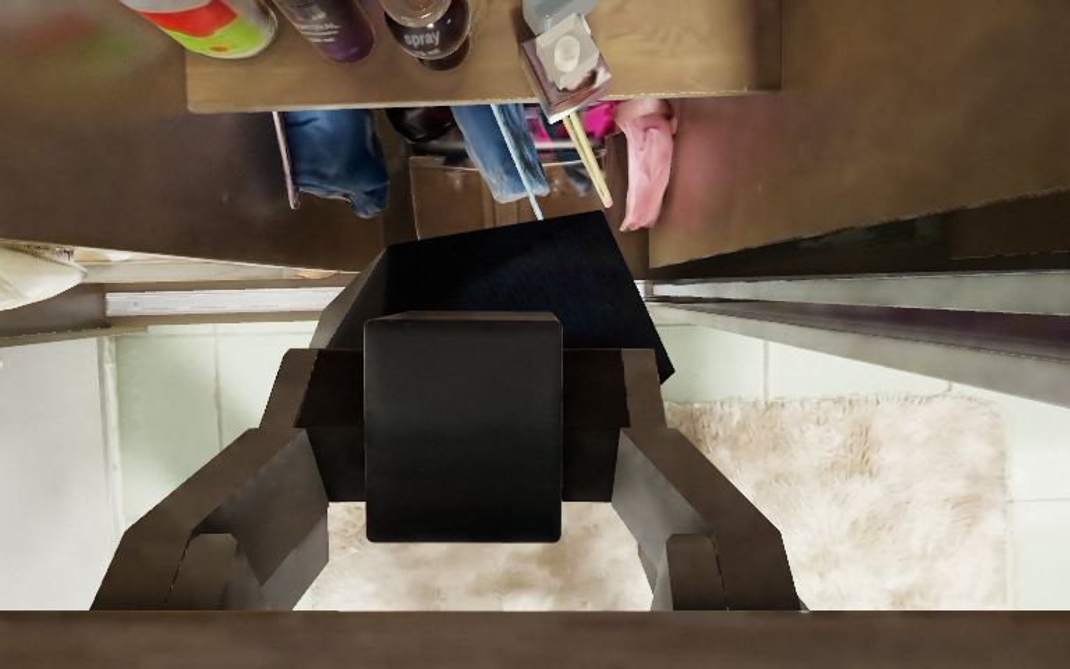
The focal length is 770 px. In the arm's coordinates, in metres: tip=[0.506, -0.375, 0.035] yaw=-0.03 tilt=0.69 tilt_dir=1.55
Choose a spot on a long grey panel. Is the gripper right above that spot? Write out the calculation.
Long grey panel: pixel (1035, 300)
Spot straight below the gripper: (480, 363)
Gap right in the picture ≈ 0.210 m
Gap up in the picture ≈ 0.008 m
Picture right, in the arm's axes = (cos(yaw), sin(yaw)) = (cos(-0.03), sin(-0.03)) = (1.000, -0.030)
Picture up, in the arm's axes = (-sin(yaw), cos(yaw)) = (0.030, 1.000)
Move = gap right * picture right + gap up * picture up = 0.210 * (1.000, -0.030) + 0.008 * (0.030, 1.000) = (0.210, 0.002) m
Goal = tip + move = (0.506, -0.375) + (0.210, 0.002) = (0.716, -0.373) m
Distance to move = sqrt(0.210^2 + 0.002^2) = 0.210 m
Lined up (within 0.02 m)? 0.210 >= 0.02, so no
